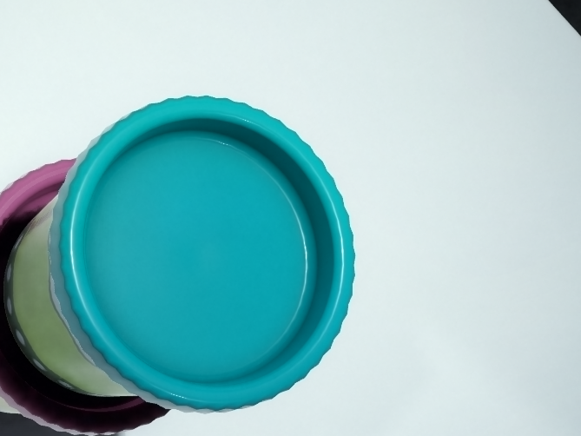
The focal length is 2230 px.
The Euclidean distance from the surface at (43, 310) to the surface at (231, 386) measures 1.5 inches.
Measured from the camera, the surface at (127, 235) is 14.1 inches away.
The distance from the camera to the surface at (231, 386) is 13.9 inches.
From the lens, the surface at (43, 310) is about 14.6 inches away.
The surface at (163, 304) lies at roughly 14.1 inches from the camera.
The depth of the surface at (276, 216) is 14.5 inches.
The distance between the camera and the surface at (103, 188) comes out to 14.0 inches.
